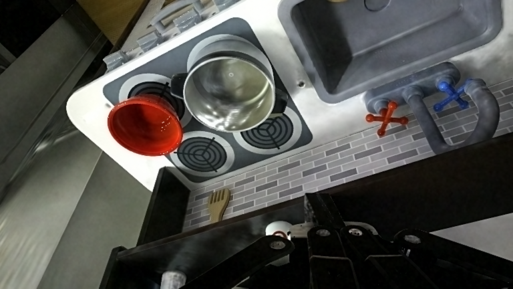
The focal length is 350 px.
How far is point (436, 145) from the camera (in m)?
0.426
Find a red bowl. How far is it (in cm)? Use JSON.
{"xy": [136, 118], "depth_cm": 57.4}
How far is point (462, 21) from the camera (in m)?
0.505
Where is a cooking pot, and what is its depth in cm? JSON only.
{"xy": [214, 90], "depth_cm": 53.9}
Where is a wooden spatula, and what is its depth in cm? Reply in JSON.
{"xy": [218, 211], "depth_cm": 62.3}
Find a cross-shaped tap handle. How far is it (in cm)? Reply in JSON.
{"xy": [387, 114], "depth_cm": 49.4}
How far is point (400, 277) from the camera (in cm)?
9.3
